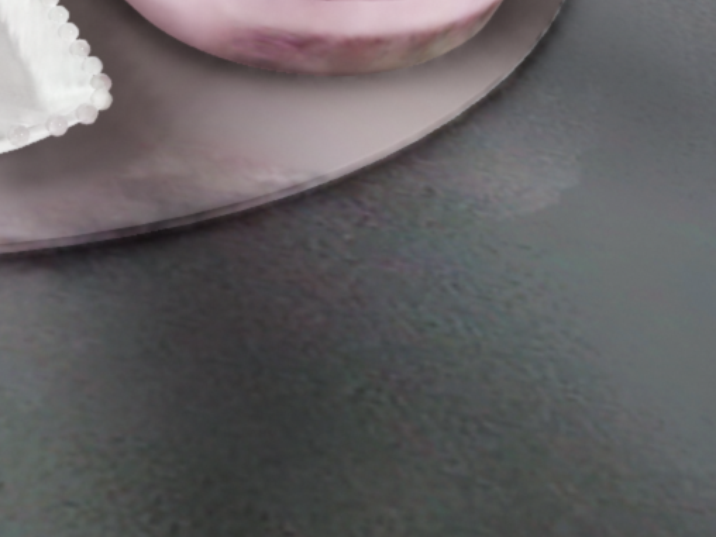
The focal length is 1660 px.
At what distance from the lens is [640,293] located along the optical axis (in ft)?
1.100

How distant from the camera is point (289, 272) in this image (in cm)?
32.5

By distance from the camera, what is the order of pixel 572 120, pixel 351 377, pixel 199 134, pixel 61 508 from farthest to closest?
pixel 572 120, pixel 199 134, pixel 351 377, pixel 61 508

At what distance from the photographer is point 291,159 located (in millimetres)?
348

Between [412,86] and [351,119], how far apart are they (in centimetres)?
2.1

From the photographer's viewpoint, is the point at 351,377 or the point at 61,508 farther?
the point at 351,377

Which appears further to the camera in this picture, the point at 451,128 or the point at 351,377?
the point at 451,128

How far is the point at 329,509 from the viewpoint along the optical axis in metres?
0.280

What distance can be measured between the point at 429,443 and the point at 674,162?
11.1 cm

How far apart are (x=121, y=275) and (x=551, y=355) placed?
0.273 feet

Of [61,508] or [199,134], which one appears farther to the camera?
[199,134]

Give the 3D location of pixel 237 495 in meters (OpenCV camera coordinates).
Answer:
(-0.020, 0.038, 0.279)

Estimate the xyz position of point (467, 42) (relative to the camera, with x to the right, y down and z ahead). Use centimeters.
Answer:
(2.6, -5.3, 39.3)

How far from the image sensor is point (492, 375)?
311mm

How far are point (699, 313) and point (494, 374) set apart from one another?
0.161 ft

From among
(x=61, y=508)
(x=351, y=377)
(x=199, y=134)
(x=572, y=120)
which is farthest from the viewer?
(x=572, y=120)

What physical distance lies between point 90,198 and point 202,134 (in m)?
0.033

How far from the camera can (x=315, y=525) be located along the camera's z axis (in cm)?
27.6

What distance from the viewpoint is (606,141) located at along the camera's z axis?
375 millimetres

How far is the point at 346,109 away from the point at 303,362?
0.079 metres

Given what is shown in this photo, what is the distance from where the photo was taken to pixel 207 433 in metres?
0.289

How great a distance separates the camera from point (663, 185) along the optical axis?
0.365 meters

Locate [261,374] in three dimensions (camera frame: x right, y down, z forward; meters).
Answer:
(-0.018, 0.019, 0.302)
